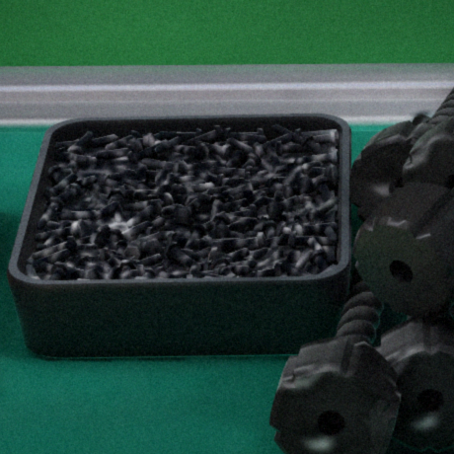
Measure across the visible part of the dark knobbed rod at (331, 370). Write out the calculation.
True size: about 2.4 cm
Opposite edges: (289, 356), (401, 394)
Size in pixels = sqrt((401 - 289)^2 + (394 - 356)^2) = 118 px
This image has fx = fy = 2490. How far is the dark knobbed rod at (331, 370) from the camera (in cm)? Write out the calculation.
Distance = focal length * true size / size in pixels = 2490 * 2.4 / 118 = 50.6 cm
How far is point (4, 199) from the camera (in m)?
0.652
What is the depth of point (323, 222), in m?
0.591
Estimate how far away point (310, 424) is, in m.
0.504
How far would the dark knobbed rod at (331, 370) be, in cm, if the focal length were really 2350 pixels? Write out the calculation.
Distance = focal length * true size / size in pixels = 2350 * 2.4 / 118 = 47.8 cm
